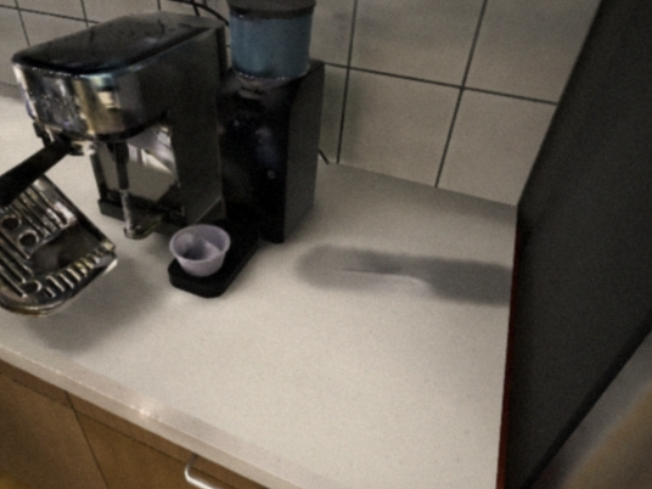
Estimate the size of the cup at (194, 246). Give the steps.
Real span ~ 8.2 cm
Opposite edges: (172, 237), (223, 259)
Apparent span = sqrt((223 - 172)**2 + (259 - 237)**2) = 56 px
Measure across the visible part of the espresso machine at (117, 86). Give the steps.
Real span ~ 31.8 cm
Opposite edges: (100, 211), (128, 14)
Apparent span = sqrt((128 - 100)**2 + (211 - 14)**2) = 199 px
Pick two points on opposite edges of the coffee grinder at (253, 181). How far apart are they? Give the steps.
Real span ~ 37.3 cm
Opposite edges: (229, 286), (291, 18)
Apparent span = sqrt((291 - 229)**2 + (286 - 18)**2) = 275 px
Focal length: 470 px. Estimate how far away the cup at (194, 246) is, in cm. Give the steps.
Distance = focal length * real span / apparent span = 470 * 8.2 / 56 = 68.8 cm
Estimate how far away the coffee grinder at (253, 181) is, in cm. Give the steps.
Distance = focal length * real span / apparent span = 470 * 37.3 / 275 = 63.7 cm
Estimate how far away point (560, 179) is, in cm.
79.0
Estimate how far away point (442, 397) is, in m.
0.559
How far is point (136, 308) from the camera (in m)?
0.654
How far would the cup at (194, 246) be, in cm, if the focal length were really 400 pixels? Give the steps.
Distance = focal length * real span / apparent span = 400 * 8.2 / 56 = 58.6 cm
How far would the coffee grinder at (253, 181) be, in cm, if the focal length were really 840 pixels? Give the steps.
Distance = focal length * real span / apparent span = 840 * 37.3 / 275 = 113.9 cm
